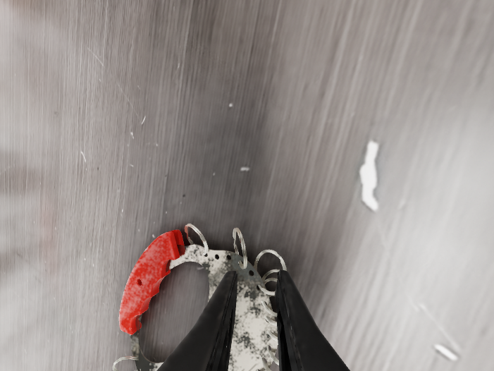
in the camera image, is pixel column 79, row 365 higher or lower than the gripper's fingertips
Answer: Lower
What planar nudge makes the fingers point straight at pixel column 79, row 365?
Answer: 20.7 cm to the left / 19.9 cm down
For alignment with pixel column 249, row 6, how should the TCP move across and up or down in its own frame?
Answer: 0.4 cm to the left / 13.5 cm up
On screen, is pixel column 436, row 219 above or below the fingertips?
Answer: Above
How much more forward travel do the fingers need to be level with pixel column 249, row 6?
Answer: Approx. 8.0 cm
